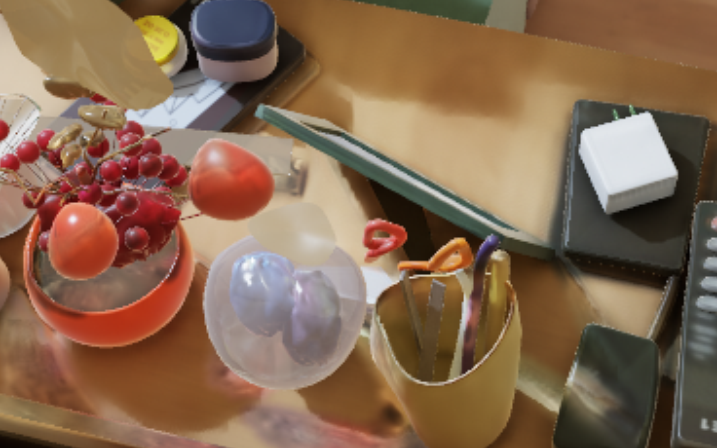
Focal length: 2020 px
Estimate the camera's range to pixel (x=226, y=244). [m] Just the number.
1.44

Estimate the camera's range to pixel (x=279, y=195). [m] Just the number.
1.46

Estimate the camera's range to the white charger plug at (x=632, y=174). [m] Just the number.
1.40

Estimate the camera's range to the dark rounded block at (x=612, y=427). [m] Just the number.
1.31

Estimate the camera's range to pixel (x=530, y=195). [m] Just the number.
1.45

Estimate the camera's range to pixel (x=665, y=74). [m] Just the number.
1.49

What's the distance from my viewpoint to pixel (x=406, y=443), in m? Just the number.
1.36

